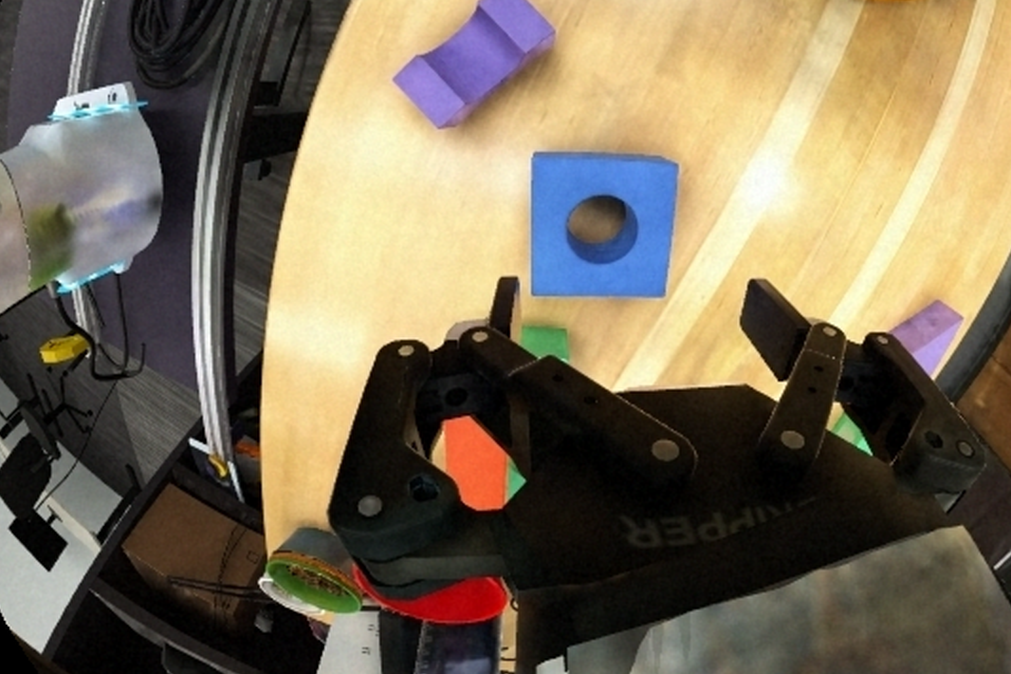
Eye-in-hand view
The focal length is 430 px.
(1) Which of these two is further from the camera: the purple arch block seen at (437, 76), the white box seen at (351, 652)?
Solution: the white box
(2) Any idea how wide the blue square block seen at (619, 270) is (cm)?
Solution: 7.5 cm
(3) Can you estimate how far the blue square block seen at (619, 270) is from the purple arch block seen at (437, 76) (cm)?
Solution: 13.8 cm
